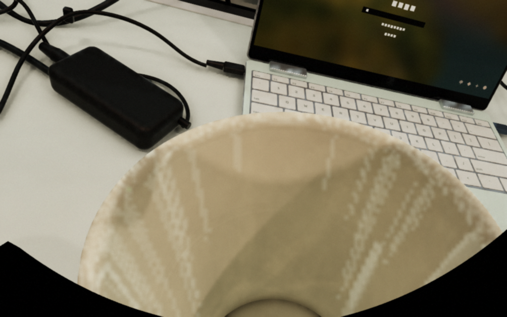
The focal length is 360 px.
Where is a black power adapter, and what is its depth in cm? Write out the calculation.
Pixel: (104, 75)
Edges: (93, 117), (127, 66)
Size in the image = √((127 - 93)² + (117 - 66)²) = 61 px
True size ≈ 5.3 cm
Depth = focal length × true size / size in the image = 360 × 5.3 / 61 = 31.3 cm
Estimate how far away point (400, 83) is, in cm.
41.2
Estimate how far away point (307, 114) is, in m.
0.097
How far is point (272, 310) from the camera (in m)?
0.138
